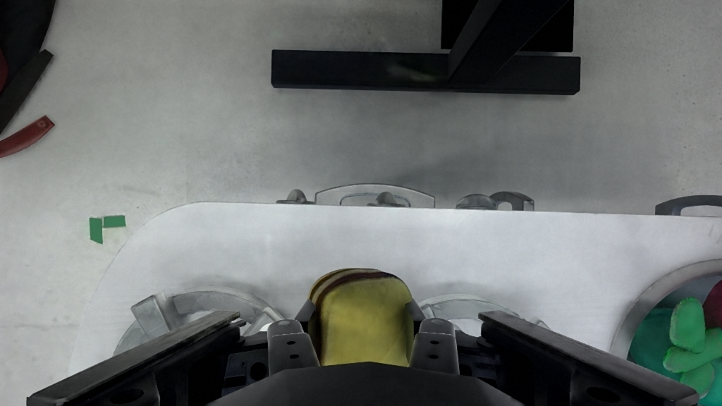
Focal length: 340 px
**Question:** Next, the distance between the spot at <248, 378> and the dark grey handle located at <672, 209>.
**Answer:** 0.568 m

**Question:** How far does the camera sit from the spot at <120, 291>?
**Answer:** 0.235 m

**Question:** depth from camera for the spot at <526, 285>
**Answer:** 0.234 m

**Question:** I need to know which of the dark grey handle located at <672, 209> and the spot at <190, 206> is farther from the camera.
**Answer:** The dark grey handle located at <672, 209>

**Question:** Which would the camera see as farther away: the spot at <424, 82> or the spot at <211, 218>?
**Answer:** The spot at <424, 82>

**Question:** For this image, determine the depth of the spot at <683, 337>.
**Answer:** 0.202 m

